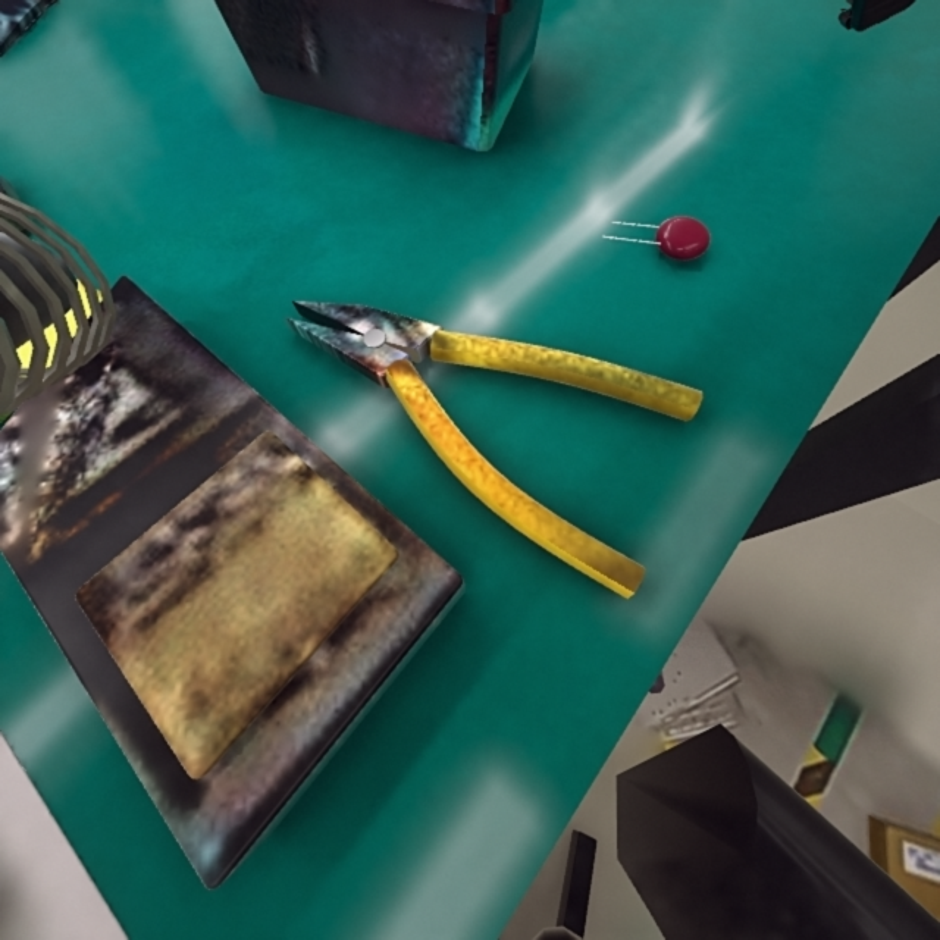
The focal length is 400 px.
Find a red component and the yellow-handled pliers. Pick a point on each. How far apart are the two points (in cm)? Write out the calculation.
Red component: pixel (671, 241), depth ≈ 14.8 cm
Yellow-handled pliers: pixel (409, 338), depth ≈ 13.4 cm
Gap across the image ≈ 10.4 cm
Depth gap = 14.8 − 13.4 = 1.4 cm
Distance = √(gap across the image² + depth gap²) = √(10.4² + 1.4²) = 10.5 cm
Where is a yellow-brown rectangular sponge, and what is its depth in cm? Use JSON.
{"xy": [243, 547], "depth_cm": 9.2}
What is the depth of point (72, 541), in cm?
9.7
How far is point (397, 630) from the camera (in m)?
0.088
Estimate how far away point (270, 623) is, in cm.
8.6
